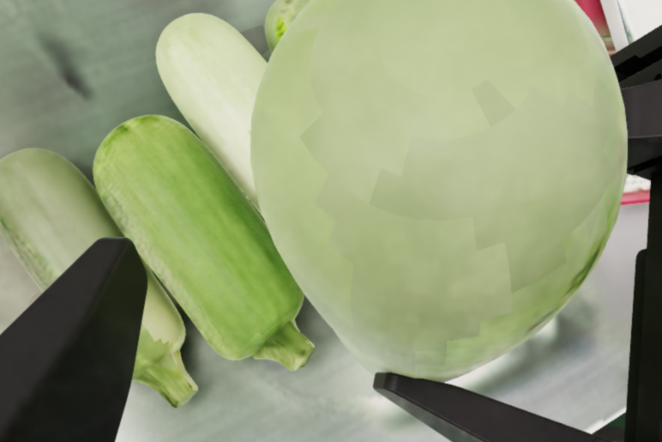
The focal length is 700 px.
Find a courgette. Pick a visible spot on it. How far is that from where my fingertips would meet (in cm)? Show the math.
Where the fingertips would meet: at (433, 258), depth ~ 10.0 cm
Courgette: at (215, 223), depth ~ 42.9 cm
Ahead = object depth - fingertip depth = 42.9 - 10.0 = 32.9 cm
Right of the fingertips ~ -12.7 cm
Down from the fingertips ~ 2.3 cm
Total distance = sqrt(ahead**2 + right**2 + down**2) = sqrt(32.9**2 + (-12.7)**2 + 2.3**2) = 35.3 cm
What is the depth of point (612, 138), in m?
0.094
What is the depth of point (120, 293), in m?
0.093
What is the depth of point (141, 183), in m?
0.426
